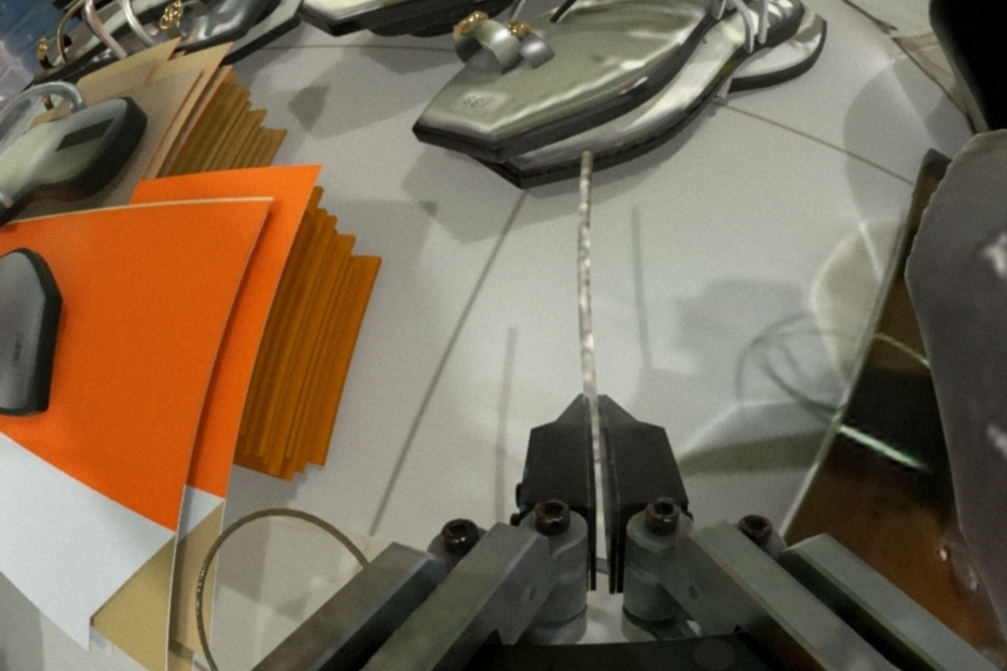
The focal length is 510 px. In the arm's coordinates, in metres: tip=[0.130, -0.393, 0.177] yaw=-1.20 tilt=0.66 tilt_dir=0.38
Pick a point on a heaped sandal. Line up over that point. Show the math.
Heaped sandal: at (355, 5)
Going straight down, the gripper lands at: (589, 443)
Offset right in the picture ≈ -0.115 m
Offset up in the picture ≈ 0.222 m
Picture right, in the arm's axes = (cos(yaw), sin(yaw)) = (cos(-1.20), sin(-1.20)) = (0.362, -0.932)
Picture up, in the arm's axes = (-sin(yaw), cos(yaw)) = (0.932, 0.362)
Move = offset right × picture right + offset up × picture up = -0.115 × (0.362, -0.932) + 0.222 × (0.932, 0.362) = (0.165, 0.188) m
Goal = tip + move = (0.130, -0.393) + (0.165, 0.188) = (0.295, -0.205) m
Distance to move = √(0.165² + 0.188²) = 0.250 m
Lined up already (within 0.02 m)? 0.250 ≥ 0.02, so no
